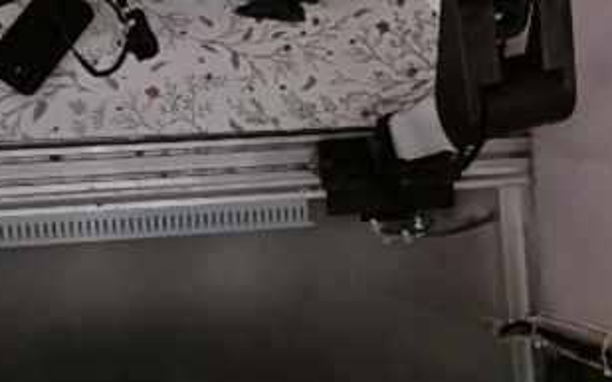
Q1. Depth to the black phone case at pixel <30, 50>, please. Use inches. No need to be exact.
A1. 32 inches

Q2. Depth to the point at <412, 125>, please. Use inches. No need to be exact.
A2. 26 inches

Q3. Depth to the point at <98, 38>, please. Use inches. No need to be exact.
A3. 33 inches

Q4. Depth to the point at <405, 129>, please. Use inches. No need to be exact.
A4. 27 inches

Q5. Depth to the point at <486, 289>, please. Use inches. No need to be exact.
A5. 35 inches

Q6. Depth to the point at <315, 64>, please. Use inches. No need to be exact.
A6. 35 inches

Q7. Please tell me the depth of the point at <76, 341> as seen from the camera. Use inches. No need to be exact.
A7. 32 inches

Q8. Guess how far the point at <38, 230> is from the lens. Use inches. No need to be exact.
A8. 32 inches

